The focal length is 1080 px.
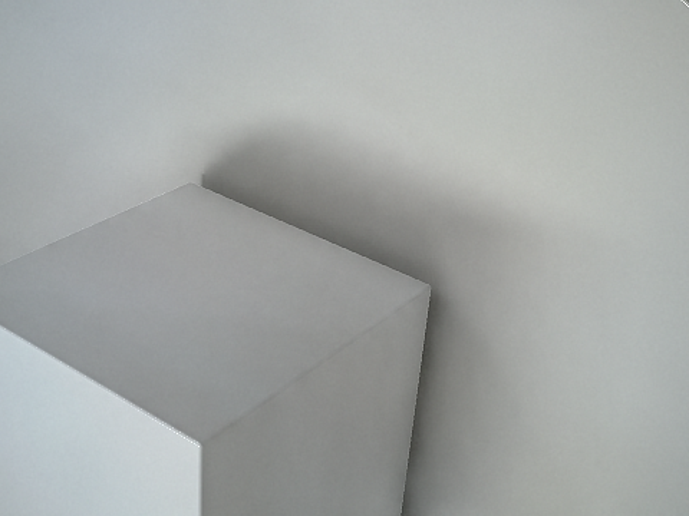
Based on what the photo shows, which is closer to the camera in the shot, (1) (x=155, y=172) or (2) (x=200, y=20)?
(2) (x=200, y=20)

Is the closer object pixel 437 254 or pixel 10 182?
pixel 437 254

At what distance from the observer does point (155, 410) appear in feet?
0.565

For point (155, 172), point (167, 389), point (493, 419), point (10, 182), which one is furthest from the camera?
point (10, 182)

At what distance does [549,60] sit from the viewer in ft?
0.563

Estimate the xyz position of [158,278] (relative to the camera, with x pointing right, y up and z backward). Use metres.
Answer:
(-0.036, -0.004, -0.207)

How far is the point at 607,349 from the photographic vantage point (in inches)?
7.53

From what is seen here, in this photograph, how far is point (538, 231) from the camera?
0.193 metres

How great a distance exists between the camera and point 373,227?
22.1 cm

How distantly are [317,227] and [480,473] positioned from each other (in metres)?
0.062

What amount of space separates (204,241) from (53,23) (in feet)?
0.219

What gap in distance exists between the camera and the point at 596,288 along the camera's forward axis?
188mm

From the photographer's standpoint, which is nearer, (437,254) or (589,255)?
(589,255)

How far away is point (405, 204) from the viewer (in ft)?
0.701

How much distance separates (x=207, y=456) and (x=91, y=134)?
0.382ft

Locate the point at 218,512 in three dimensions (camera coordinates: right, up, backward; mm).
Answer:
(-21, -42, -177)

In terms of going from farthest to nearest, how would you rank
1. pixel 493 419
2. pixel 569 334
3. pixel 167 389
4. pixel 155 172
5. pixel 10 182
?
pixel 10 182, pixel 155 172, pixel 493 419, pixel 569 334, pixel 167 389

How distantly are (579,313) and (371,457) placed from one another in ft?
0.176

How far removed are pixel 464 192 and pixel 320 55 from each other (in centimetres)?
3.9

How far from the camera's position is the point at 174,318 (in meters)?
0.195

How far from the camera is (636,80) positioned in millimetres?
160

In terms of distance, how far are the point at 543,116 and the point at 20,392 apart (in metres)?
0.103

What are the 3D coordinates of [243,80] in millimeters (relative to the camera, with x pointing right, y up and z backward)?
(-21, 37, -227)
